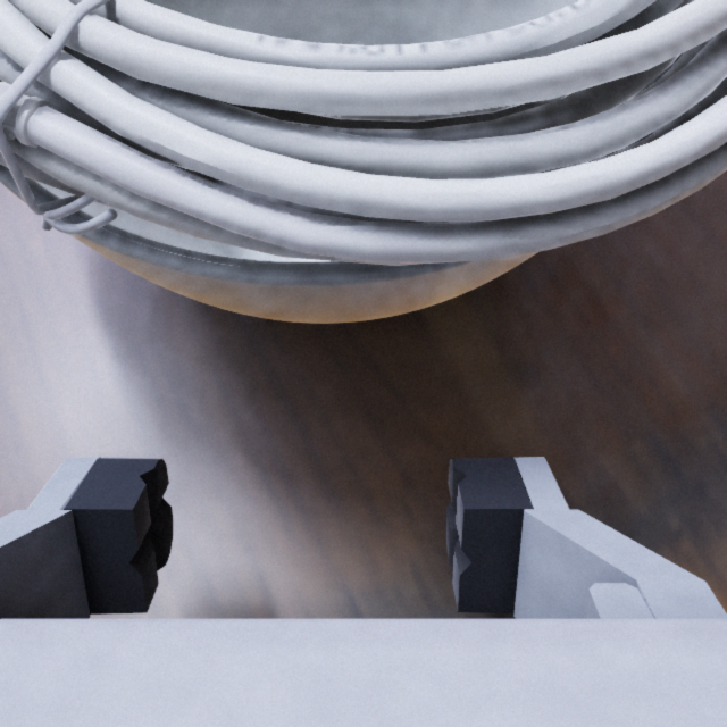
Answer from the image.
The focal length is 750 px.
Is the spot at x=252, y=525 less than 10 inches from the camera? Yes.
So which is further, the spot at x=652, y=375 or the spot at x=644, y=142? Between the spot at x=652, y=375 and the spot at x=644, y=142, the more distant from the lens is the spot at x=652, y=375.
how far the spot at x=652, y=375 from the spot at x=592, y=588 The spot at x=652, y=375 and the spot at x=592, y=588 sit about 3.9 inches from each other.
What's farther from the viewpoint: the spot at x=402, y=524 or the spot at x=644, y=662? Measured from the camera, the farther of the spot at x=402, y=524 and the spot at x=644, y=662 is the spot at x=402, y=524.
The spot at x=592, y=588 — depth? Relative to the camera, the spot at x=592, y=588 sits at a depth of 3.3 inches.
